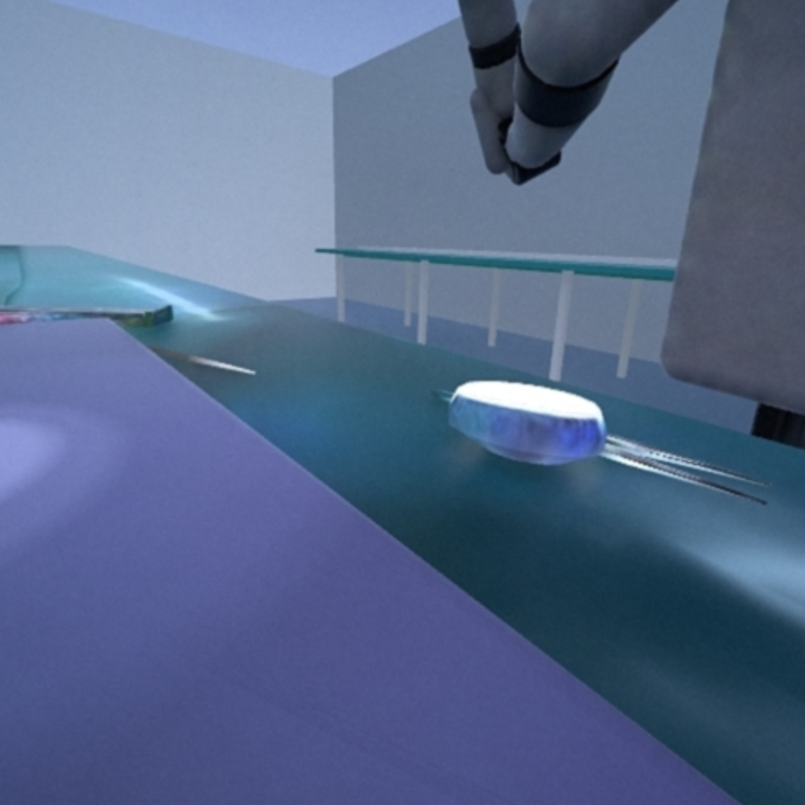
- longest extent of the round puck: 5.8 cm
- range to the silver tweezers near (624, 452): 17.2 cm
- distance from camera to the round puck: 16.0 cm
